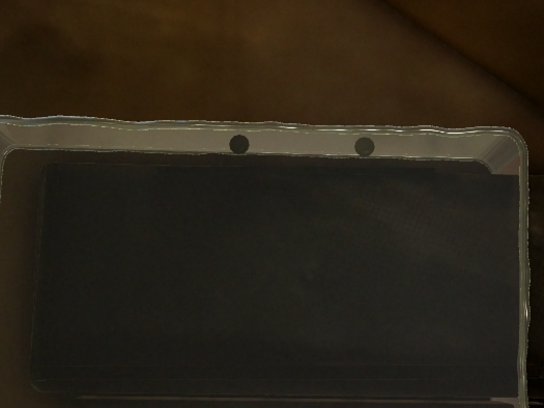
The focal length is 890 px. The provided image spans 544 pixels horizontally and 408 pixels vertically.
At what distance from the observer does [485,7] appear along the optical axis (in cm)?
11.4

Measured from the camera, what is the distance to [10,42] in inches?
5.07

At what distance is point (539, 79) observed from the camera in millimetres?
121

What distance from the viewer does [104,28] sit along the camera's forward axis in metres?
0.13

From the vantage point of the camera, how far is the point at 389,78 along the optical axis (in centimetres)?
12.8

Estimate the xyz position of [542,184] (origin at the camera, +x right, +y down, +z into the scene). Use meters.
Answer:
(0.035, -0.002, 0.115)

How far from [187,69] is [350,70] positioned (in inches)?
0.93

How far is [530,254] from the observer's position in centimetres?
11.3

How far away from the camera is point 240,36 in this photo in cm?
12.9

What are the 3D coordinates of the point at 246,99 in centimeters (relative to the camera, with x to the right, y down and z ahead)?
(-0.4, -1.5, 12.8)

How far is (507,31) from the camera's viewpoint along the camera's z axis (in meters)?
0.12

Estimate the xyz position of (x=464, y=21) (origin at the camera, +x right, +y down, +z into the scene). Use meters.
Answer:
(0.026, -0.024, 0.120)

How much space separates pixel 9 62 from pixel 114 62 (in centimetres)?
1.5

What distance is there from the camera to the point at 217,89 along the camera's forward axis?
0.13 m

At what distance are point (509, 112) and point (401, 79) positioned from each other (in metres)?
0.02

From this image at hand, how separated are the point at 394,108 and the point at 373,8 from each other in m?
0.01

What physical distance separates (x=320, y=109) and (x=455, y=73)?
2.0 cm

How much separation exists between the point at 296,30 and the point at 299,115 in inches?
0.50
